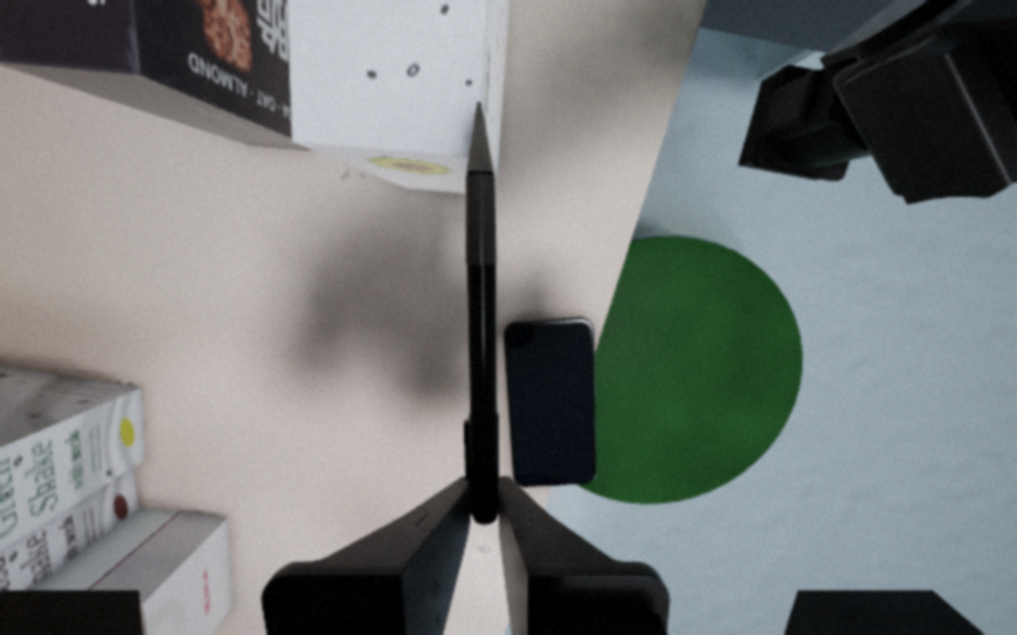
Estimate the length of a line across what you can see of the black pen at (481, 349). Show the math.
True size ≈ 14.1 cm
Edge pixels: (481, 101), (481, 523)
Size in the image = 523 - 101 = 422 px
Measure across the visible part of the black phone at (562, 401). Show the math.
True size ≈ 7.3 cm
Edge pixels: (508, 403), (595, 400)
Size in the image = √((595 - 508)² + (403 - 400)²) = 87 px
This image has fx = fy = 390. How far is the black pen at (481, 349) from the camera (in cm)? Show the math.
Depth = focal length · true size / size in the image = 390 · 14.1 / 422 = 13.0 cm
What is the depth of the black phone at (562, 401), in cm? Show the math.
Depth = focal length · true size / size in the image = 390 · 7.3 / 87 = 32.7 cm
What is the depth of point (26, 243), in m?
0.311
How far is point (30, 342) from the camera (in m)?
0.328
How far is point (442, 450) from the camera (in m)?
0.348
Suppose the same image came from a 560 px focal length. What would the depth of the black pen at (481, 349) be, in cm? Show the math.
Depth = focal length · true size / size in the image = 560 · 14.1 / 422 = 18.7 cm
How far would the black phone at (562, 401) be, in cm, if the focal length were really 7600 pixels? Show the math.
Depth = focal length · true size / size in the image = 7600 · 7.3 / 87 = 637.7 cm
